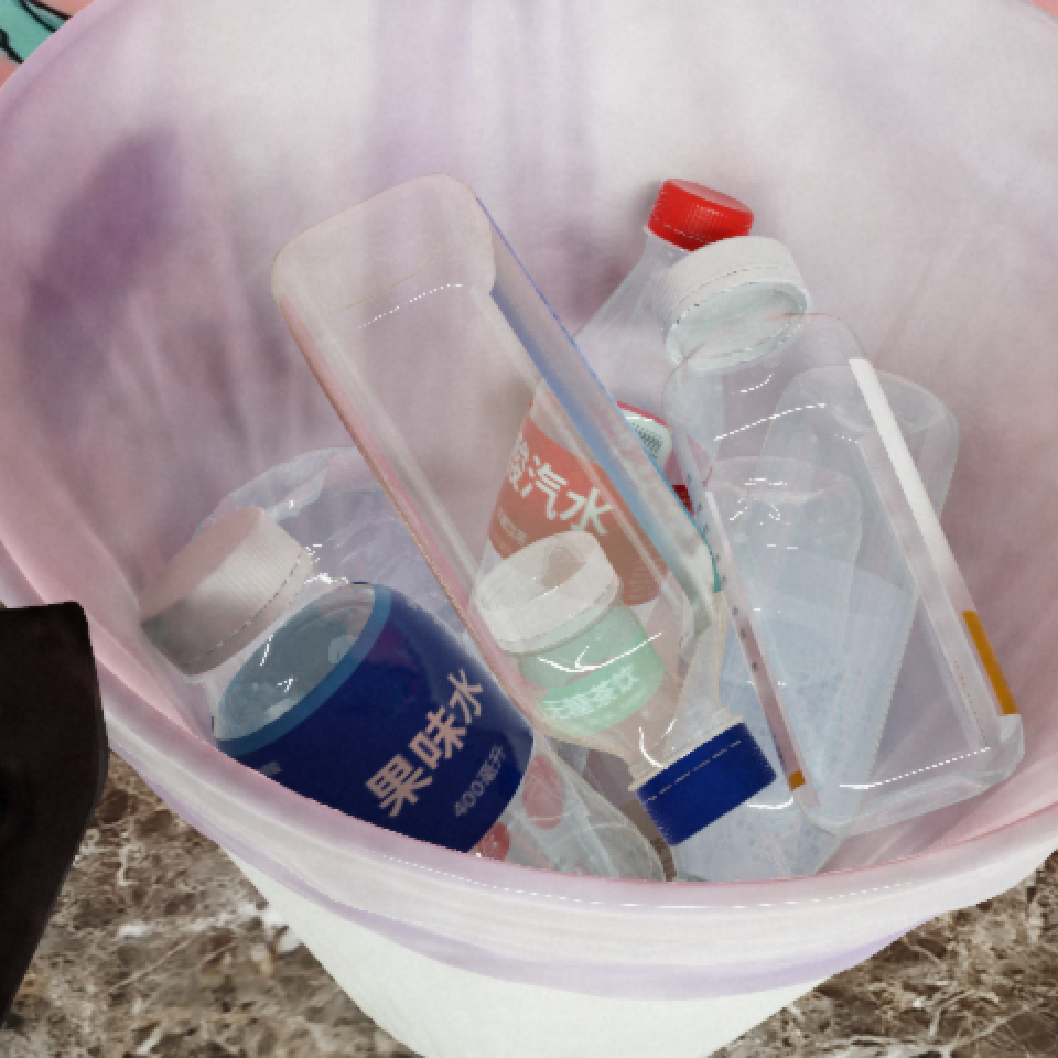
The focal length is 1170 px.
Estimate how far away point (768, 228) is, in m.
0.362
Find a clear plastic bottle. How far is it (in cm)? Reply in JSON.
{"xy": [618, 635], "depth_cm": 26.5}
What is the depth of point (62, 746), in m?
0.088
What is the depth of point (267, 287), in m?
0.318
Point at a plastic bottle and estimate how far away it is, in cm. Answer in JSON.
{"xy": [807, 486], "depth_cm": 27.1}
